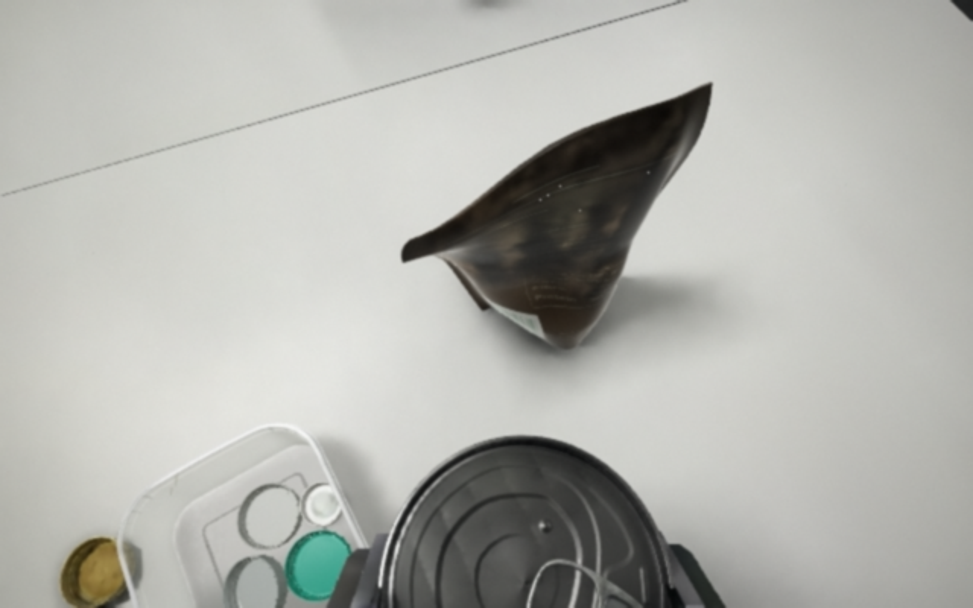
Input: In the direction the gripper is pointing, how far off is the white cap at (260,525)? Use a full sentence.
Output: Along the gripper's pointing direction, the white cap at (260,525) lies ahead of the fingertips by 17 cm.
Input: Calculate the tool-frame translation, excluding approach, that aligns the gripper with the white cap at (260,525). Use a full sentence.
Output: Move the gripper 16 cm to the left and 9 cm down.
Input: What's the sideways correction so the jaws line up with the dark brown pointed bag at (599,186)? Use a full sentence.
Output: I need to move sideways to line up with the dark brown pointed bag at (599,186), and the move is 4 cm to the right.
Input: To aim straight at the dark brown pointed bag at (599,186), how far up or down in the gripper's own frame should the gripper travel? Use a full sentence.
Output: In the gripper's frame, the dark brown pointed bag at (599,186) sits relative to its pointing line, up or down, at 12 cm up.
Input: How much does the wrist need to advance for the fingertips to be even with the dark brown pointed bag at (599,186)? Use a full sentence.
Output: Measured along the approach axis, the fingertips are short of the dark brown pointed bag at (599,186) by 10 cm.
